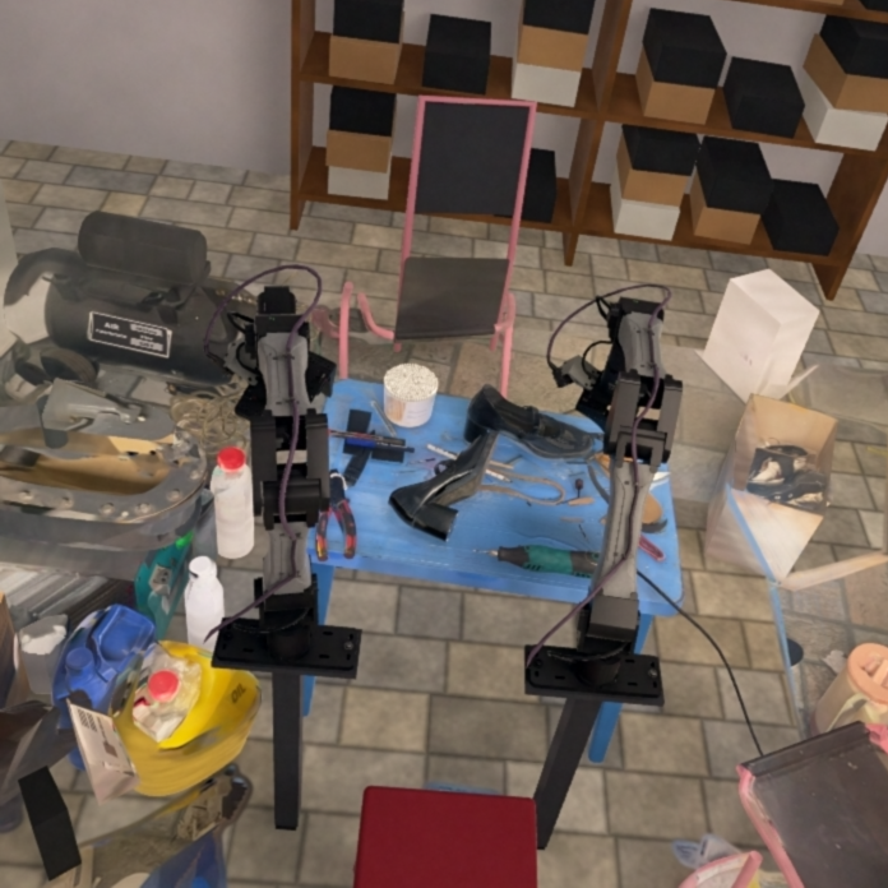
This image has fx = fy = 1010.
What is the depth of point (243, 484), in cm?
214.3
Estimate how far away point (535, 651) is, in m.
1.46
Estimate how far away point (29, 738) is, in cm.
160.7
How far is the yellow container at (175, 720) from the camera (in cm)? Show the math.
Physical span ≈ 28.7 cm
Endpoints: (144, 794), (206, 650)
Span in pixels = √((206 − 144)² + (794 − 650)²) = 157 px
Depth = focal length × physical span ÷ span in pixels = 1010 × 28.7 ÷ 157 = 184.6 cm
